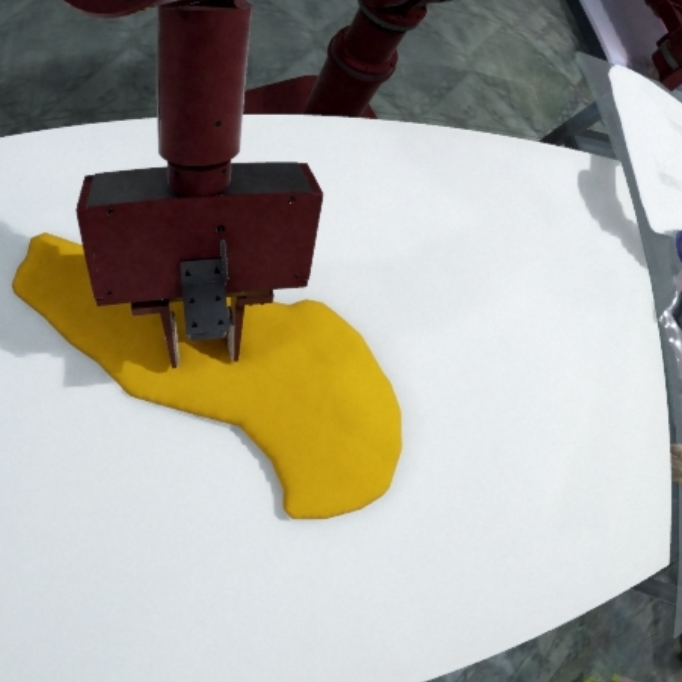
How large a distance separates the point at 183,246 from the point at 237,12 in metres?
0.137

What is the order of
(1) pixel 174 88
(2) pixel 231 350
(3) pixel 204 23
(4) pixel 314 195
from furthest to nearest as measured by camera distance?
(2) pixel 231 350
(4) pixel 314 195
(1) pixel 174 88
(3) pixel 204 23

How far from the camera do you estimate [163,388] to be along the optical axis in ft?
1.216

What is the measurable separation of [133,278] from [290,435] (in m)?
0.181

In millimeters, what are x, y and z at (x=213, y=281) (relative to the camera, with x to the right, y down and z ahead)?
(-79, -38, 295)

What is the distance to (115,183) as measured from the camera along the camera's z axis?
253 millimetres

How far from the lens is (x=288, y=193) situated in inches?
10.56

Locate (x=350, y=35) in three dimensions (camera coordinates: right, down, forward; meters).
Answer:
(0.023, -0.584, 0.803)

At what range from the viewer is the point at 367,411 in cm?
39.9

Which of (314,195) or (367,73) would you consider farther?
(367,73)

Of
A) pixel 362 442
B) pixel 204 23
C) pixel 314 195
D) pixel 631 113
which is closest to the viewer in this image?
pixel 204 23

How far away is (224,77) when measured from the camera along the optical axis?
0.206 metres

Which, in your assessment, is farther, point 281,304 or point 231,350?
point 281,304

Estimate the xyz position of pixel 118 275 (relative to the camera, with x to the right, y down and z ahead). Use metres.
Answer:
(-0.134, -0.041, 0.271)

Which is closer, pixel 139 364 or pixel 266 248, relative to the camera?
pixel 266 248

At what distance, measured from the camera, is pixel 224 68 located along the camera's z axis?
203 mm

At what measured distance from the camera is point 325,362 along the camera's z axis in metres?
0.394

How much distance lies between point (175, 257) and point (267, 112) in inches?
47.56

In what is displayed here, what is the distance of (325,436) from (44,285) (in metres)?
0.270

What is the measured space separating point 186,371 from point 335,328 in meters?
0.129

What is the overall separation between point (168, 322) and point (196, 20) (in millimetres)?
203

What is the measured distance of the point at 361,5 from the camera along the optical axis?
0.714 meters

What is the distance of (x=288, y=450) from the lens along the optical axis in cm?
38.7
